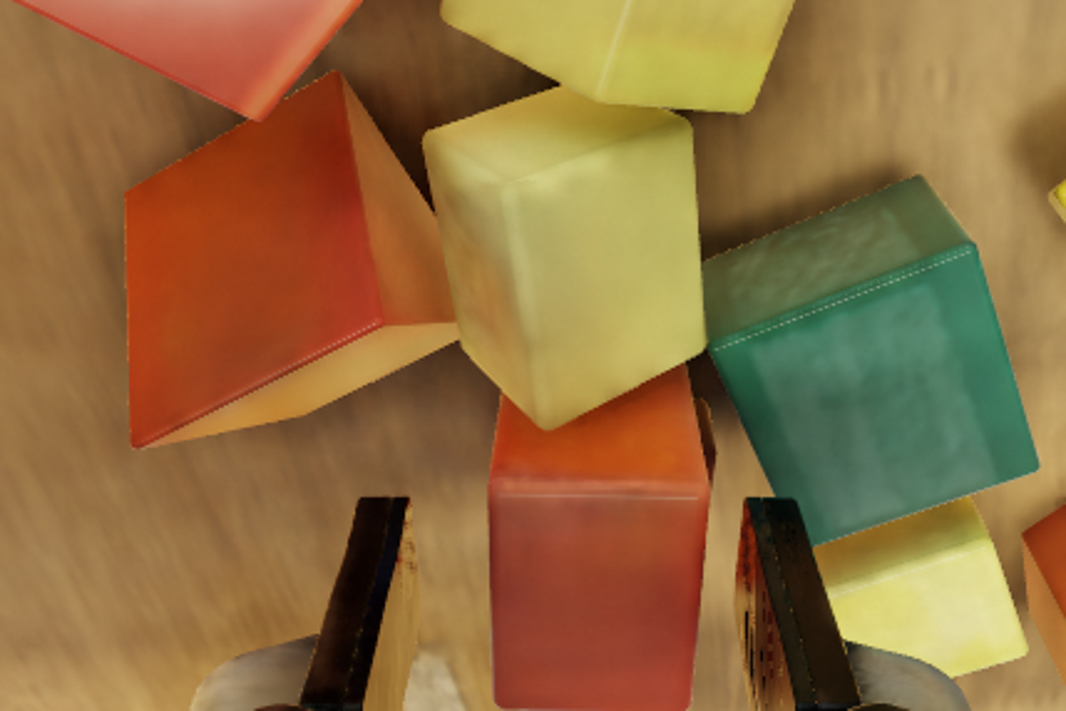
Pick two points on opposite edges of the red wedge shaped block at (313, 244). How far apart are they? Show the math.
Real size ~ 4.6 cm
Endpoints: (126, 337), (419, 193)
Size in pixels = sqrt((419 - 126)**2 + (337 - 193)**2) = 326 px
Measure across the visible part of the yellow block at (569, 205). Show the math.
Real size ~ 4.4 cm
Endpoints: (547, 89), (608, 399)
Size in pixels = sqrt((608 - 547)**2 + (399 - 89)**2) = 316 px
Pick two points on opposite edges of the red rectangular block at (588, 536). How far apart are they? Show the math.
Real size ~ 2.6 cm
Endpoints: (489, 536), (705, 536)
Size in pixels = 705 - 489 = 216 px
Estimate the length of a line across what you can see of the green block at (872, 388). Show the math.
Real size ~ 4.7 cm
Endpoints: (815, 216), (914, 513)
Size in pixels = sqrt((914 - 815)**2 + (513 - 216)**2) = 313 px
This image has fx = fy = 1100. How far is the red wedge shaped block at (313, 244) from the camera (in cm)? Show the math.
Distance from the camera = focal length * real size / size in pixels = 1100 * 4.6 / 326 = 15.5 cm
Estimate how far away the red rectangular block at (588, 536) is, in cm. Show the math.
Distance from the camera = focal length * real size / size in pixels = 1100 * 2.6 / 216 = 13.2 cm
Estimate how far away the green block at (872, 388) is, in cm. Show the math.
Distance from the camera = focal length * real size / size in pixels = 1100 * 4.7 / 313 = 16.5 cm
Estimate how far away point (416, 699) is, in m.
0.225
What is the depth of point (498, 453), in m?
0.137
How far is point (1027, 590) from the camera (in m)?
0.205
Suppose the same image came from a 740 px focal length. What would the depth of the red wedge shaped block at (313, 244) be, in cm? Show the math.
Distance from the camera = focal length * real size / size in pixels = 740 * 4.6 / 326 = 10.4 cm
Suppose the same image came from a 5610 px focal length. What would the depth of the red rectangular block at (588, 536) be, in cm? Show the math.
Distance from the camera = focal length * real size / size in pixels = 5610 * 2.6 / 216 = 67.5 cm
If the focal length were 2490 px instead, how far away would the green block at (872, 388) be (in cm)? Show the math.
Distance from the camera = focal length * real size / size in pixels = 2490 * 4.7 / 313 = 37.4 cm
